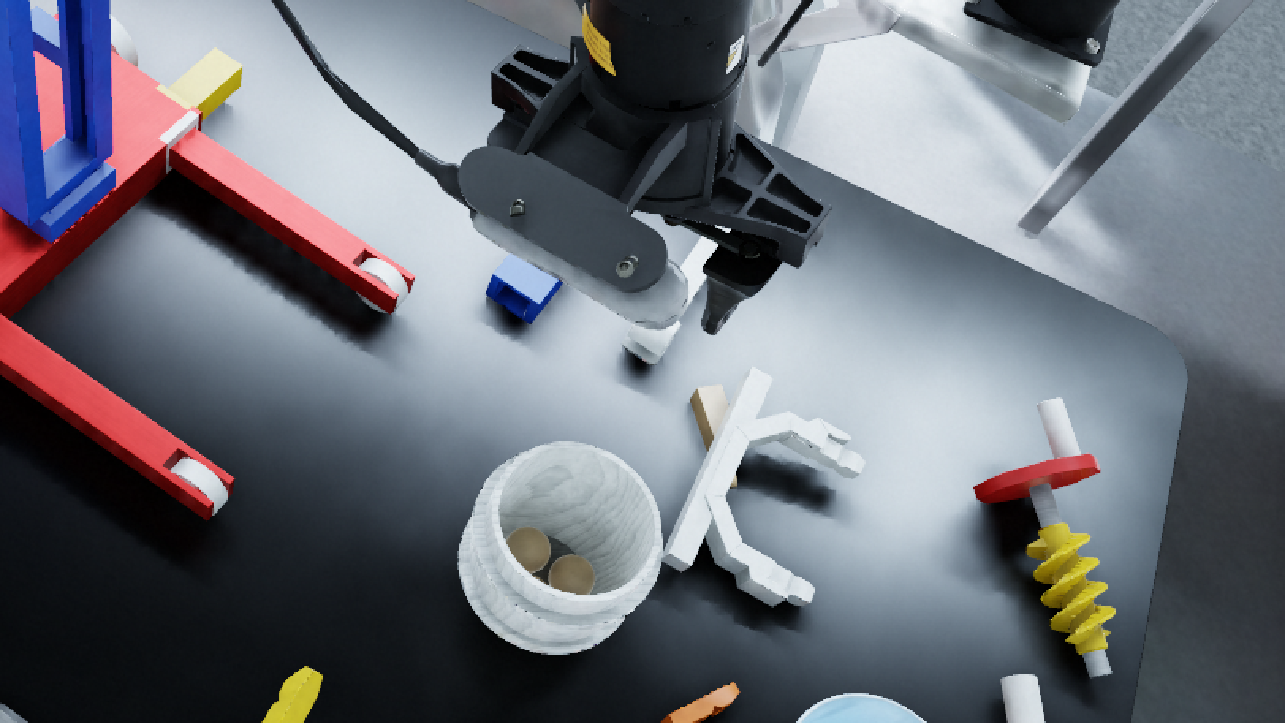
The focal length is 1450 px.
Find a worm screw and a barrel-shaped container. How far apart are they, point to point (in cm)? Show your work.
Worm screw: at (1021, 486), depth: about 69.5 cm
Barrel-shaped container: at (617, 530), depth: about 63.7 cm
Difference in the image plane: about 20.0 cm
Depth difference = 69.5 - 63.7 = 5.8 cm
Straight-line distance = sqrt(difference in the image plane^2 + depth difference^2) = sqrt(20.0^2 + 5.8^2) = 20.8 cm
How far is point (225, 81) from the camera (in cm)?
73.2
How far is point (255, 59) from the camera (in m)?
0.777
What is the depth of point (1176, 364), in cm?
80.1
